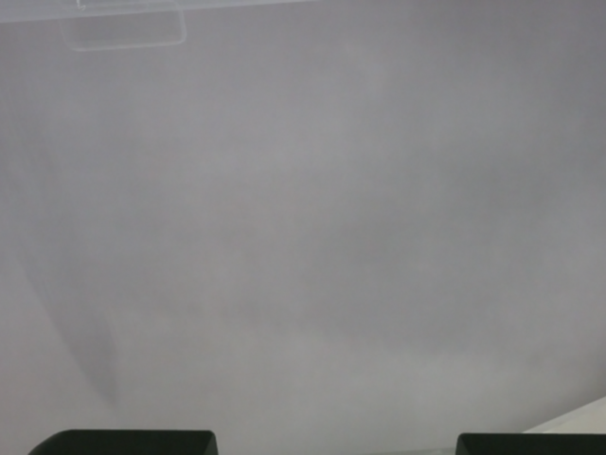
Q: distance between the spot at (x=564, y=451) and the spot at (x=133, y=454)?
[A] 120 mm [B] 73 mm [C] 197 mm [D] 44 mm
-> D
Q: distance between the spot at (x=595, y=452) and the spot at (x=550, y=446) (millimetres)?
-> 4 mm
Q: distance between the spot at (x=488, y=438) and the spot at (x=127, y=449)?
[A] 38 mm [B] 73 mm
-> A
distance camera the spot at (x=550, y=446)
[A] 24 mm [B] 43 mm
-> B
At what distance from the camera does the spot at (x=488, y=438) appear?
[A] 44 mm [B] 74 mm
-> A
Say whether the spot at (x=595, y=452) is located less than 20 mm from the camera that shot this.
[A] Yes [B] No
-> B
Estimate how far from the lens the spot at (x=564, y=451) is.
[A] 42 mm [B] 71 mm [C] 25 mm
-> A
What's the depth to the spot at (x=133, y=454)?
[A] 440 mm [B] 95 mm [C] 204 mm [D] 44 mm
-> D
